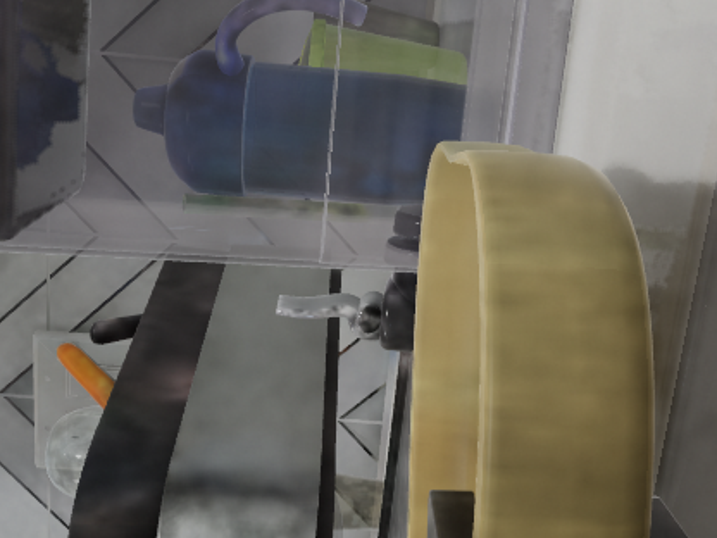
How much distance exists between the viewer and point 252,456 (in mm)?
438

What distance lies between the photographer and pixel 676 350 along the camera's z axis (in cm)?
21.0

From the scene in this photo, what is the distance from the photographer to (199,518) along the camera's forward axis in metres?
0.412

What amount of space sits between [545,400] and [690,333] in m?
0.083

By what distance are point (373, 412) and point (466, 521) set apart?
0.763 m

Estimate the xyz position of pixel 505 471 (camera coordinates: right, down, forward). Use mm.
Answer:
(19, 27, 136)

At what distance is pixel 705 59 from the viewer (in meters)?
0.205

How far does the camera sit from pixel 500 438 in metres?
0.136

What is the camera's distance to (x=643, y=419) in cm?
13.8

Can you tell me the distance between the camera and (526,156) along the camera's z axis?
0.561ft

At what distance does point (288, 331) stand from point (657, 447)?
1.125ft

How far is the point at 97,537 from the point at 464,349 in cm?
20.4

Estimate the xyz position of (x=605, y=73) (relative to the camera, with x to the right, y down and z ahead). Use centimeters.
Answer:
(6.7, -5.3, 28.0)

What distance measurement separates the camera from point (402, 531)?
2.162ft
